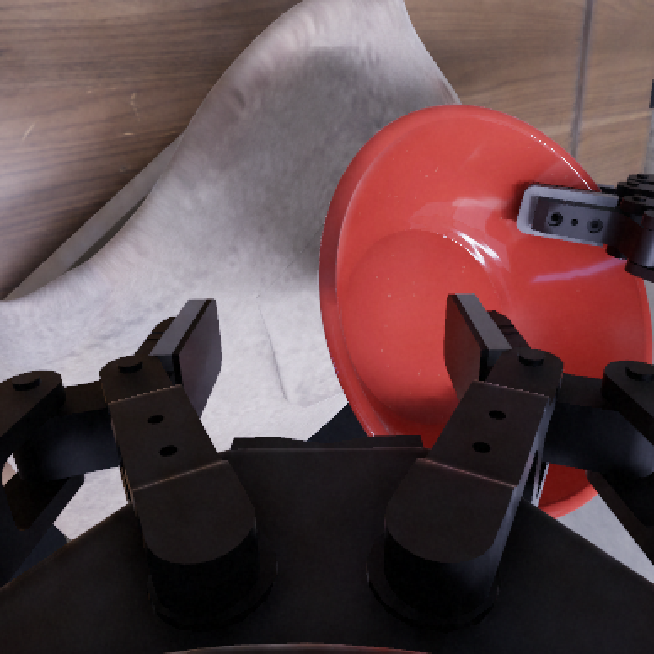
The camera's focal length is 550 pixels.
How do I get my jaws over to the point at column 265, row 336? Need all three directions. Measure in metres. 0.044 meters to the left; 0.087 meters down; 0.180 meters forward.
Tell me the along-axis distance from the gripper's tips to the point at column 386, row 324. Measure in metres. 0.083 meters.
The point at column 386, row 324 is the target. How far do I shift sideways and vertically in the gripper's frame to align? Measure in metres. 0.024 meters to the right; 0.035 meters down.
